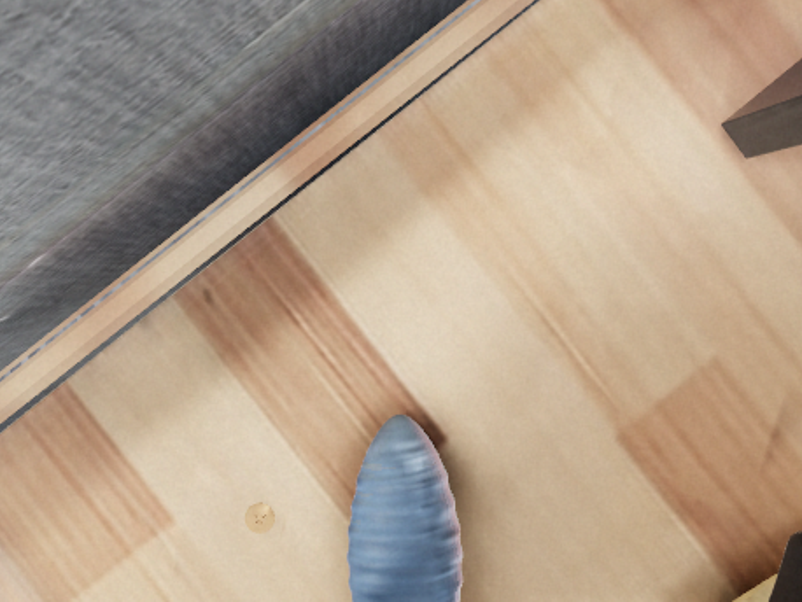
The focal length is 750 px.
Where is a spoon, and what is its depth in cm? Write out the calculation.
Location: (386, 553)
Edge pixels: (350, 508), (455, 508)
Apparent size = 455 - 350 = 105 px
Real size: about 2.3 cm
Depth = focal length * real size / apparent size = 750 * 2.3 / 105 = 16.4 cm
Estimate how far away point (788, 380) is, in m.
0.175
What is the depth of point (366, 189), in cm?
17.7
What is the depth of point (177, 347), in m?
0.176
